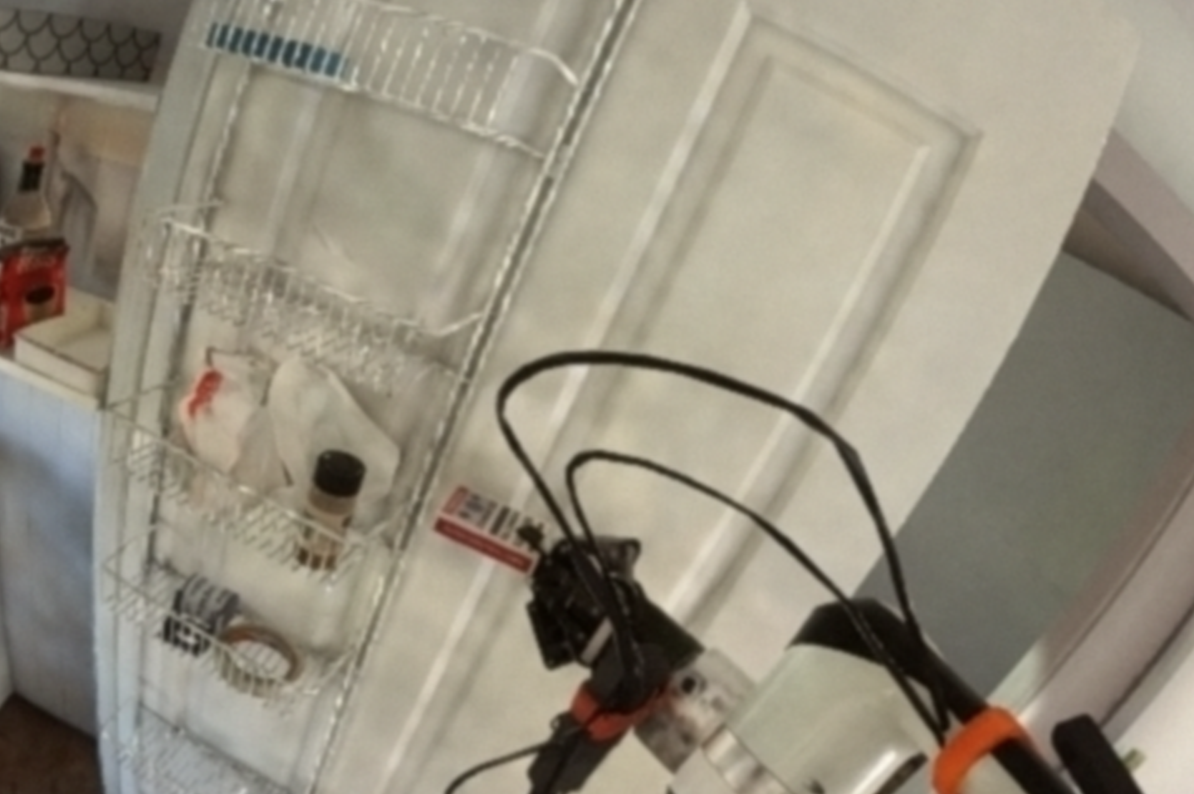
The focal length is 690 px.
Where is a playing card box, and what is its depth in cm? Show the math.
Pixel: (461, 511)
Endpoints: (441, 505), (527, 544)
Size in pixels = sqrt((527 - 441)**2 + (544 - 505)**2) = 94 px
Actual size ~ 7.6 cm
Distance from the camera = focal length * actual size / size in pixels = 690 * 7.6 / 94 = 55.8 cm
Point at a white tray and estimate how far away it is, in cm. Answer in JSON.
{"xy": [49, 332], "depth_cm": 81.8}
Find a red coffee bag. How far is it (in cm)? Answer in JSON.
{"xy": [41, 285], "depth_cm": 81.0}
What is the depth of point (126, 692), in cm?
93.3
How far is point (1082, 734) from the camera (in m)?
0.380
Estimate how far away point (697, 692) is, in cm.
42.9
